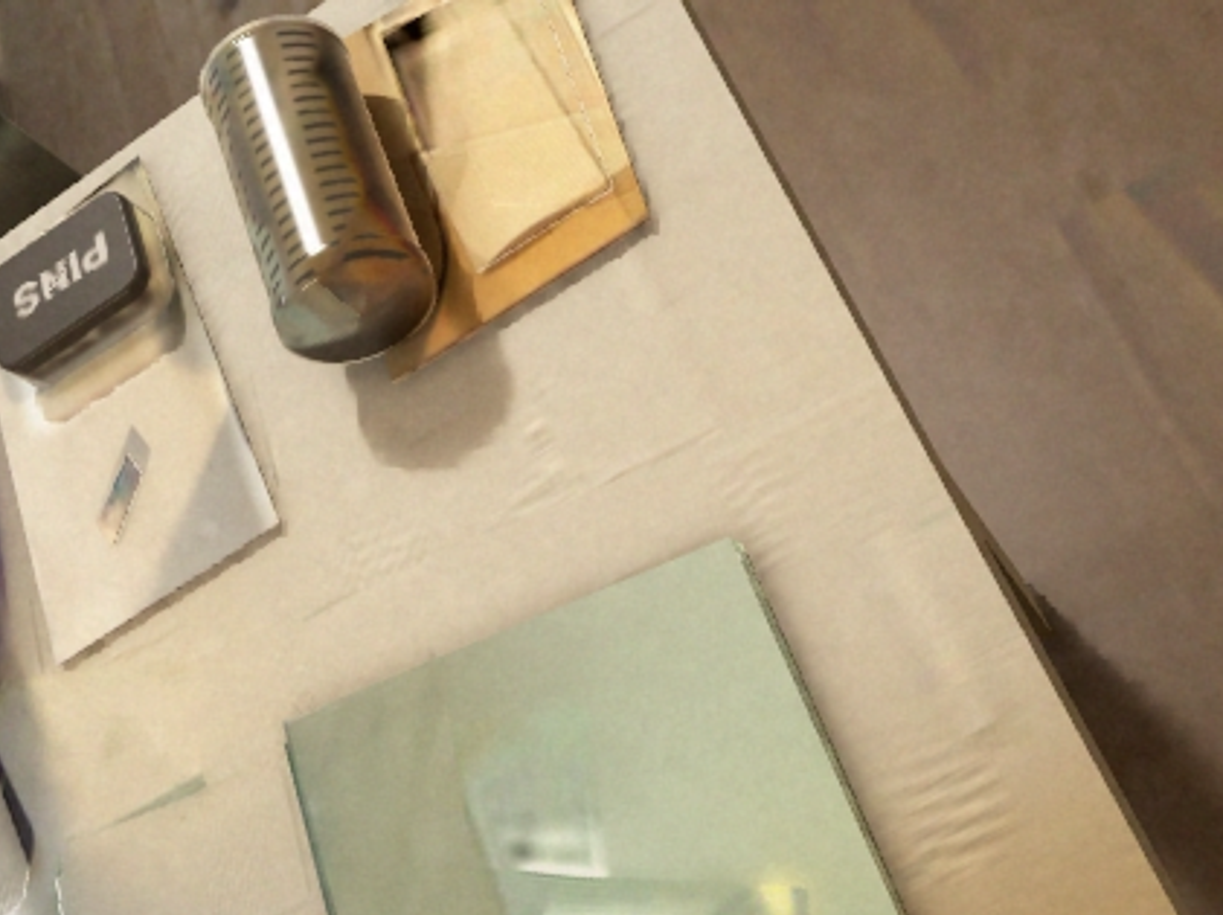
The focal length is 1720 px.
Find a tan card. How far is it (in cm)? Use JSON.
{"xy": [463, 65], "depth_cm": 84.5}
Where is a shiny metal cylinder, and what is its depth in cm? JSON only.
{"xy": [274, 135], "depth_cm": 79.1}
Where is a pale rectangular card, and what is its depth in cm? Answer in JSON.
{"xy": [169, 434], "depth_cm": 86.1}
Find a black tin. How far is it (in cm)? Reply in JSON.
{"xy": [45, 329], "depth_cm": 88.5}
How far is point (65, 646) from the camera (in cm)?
85.0
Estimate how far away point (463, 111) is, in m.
0.835
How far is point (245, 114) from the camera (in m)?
0.804
